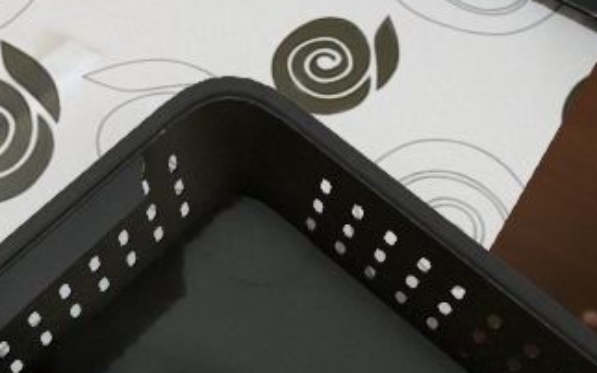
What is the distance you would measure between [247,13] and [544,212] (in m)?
0.128

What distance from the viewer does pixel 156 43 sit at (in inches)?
12.35

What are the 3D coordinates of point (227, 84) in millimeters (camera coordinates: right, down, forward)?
(-21, -29, 244)

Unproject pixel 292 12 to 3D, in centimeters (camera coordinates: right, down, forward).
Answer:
(-0.3, -6.6, 32.8)

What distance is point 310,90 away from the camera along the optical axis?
1.026ft

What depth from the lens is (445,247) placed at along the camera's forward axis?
23.1 centimetres

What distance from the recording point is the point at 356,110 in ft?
1.021

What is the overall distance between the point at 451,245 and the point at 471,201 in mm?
72

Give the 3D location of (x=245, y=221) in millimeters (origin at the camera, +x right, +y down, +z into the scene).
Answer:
(-18, 12, 279)

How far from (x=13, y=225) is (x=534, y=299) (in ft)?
0.531

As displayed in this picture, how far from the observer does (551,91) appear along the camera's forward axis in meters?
0.325

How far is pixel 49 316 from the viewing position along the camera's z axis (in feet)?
0.782

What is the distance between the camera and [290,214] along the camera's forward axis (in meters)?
0.277

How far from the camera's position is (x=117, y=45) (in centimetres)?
31.1

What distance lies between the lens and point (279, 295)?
0.270 meters
